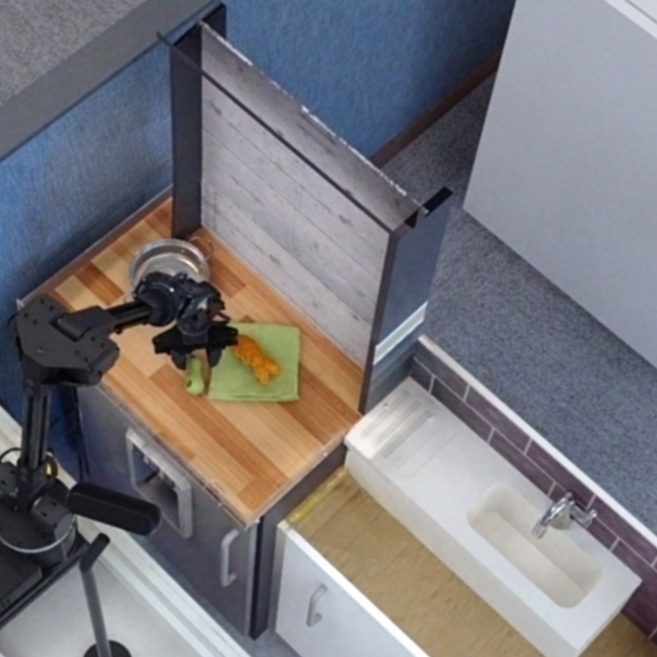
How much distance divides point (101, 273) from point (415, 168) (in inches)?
36.51

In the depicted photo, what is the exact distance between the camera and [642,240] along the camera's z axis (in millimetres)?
2398

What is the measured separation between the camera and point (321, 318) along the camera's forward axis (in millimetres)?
1983

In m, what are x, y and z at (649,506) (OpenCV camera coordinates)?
(0.510, 0.283, 2.542)

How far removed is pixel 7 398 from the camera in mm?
2292

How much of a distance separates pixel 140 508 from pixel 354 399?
526 millimetres

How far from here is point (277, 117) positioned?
5.625 ft

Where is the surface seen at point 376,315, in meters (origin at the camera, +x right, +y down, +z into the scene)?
(0.053, -0.015, 1.744)

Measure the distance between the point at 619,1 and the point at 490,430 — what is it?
2.014ft

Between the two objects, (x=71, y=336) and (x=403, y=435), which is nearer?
(x=71, y=336)

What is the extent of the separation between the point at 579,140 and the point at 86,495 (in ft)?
3.72

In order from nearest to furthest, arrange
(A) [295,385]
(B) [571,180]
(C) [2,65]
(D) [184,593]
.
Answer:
1. (D) [184,593]
2. (A) [295,385]
3. (B) [571,180]
4. (C) [2,65]

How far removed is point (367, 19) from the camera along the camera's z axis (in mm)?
2356

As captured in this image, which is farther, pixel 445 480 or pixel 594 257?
pixel 594 257

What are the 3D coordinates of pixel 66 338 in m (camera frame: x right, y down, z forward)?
(-0.258, 0.010, 1.544)

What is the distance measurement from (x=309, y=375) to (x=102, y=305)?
0.28 meters

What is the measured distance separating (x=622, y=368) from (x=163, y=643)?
43.04 inches

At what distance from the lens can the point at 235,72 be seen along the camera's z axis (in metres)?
1.72

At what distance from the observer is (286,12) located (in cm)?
213.8

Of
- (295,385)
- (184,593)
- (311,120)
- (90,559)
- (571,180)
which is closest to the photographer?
(90,559)

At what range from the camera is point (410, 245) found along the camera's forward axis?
163.3 cm

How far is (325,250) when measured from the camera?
6.053 feet

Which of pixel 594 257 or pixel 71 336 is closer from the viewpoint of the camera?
pixel 71 336
